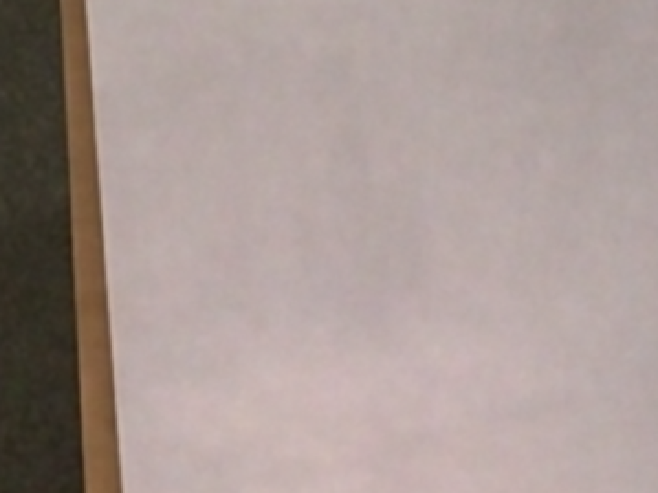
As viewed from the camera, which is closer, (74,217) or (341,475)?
(341,475)

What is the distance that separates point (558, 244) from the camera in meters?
0.38

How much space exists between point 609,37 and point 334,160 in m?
0.08

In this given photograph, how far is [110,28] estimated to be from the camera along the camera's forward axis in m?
0.38

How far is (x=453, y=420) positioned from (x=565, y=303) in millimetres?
43

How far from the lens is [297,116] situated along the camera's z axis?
38.3 cm

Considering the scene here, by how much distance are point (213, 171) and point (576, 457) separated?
0.394ft

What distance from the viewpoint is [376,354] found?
14.74 inches

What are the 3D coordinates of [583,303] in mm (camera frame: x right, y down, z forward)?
(66, 15, 380)

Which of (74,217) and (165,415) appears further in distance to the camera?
(74,217)

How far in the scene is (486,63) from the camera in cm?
38.8

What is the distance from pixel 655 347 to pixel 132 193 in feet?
0.47

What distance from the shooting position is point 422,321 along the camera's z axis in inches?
14.83

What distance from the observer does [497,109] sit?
387mm

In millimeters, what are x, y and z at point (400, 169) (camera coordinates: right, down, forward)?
(19, -20, 382)

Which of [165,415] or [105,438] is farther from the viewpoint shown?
[105,438]

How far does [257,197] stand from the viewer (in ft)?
1.24

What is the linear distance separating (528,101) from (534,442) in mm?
90

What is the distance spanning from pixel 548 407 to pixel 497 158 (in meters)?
0.07

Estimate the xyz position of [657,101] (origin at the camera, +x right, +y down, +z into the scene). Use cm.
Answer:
(8.6, -3.8, 39.0)

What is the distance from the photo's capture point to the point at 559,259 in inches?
15.02
